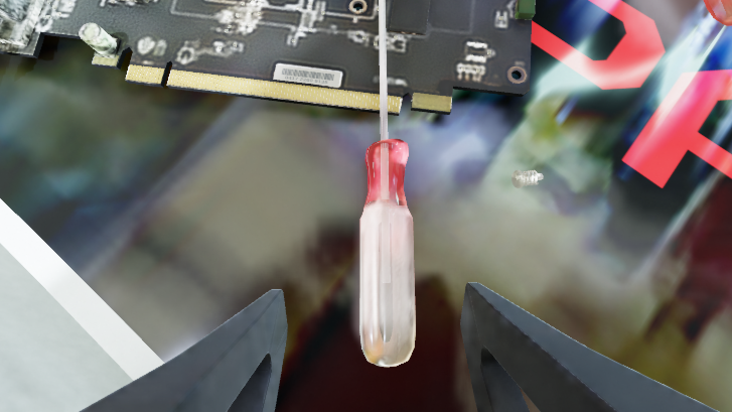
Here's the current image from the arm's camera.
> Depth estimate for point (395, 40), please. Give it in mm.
105 mm
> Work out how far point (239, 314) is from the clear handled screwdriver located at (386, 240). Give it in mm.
36 mm
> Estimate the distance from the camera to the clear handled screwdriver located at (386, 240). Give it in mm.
83 mm
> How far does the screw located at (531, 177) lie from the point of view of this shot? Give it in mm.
96 mm
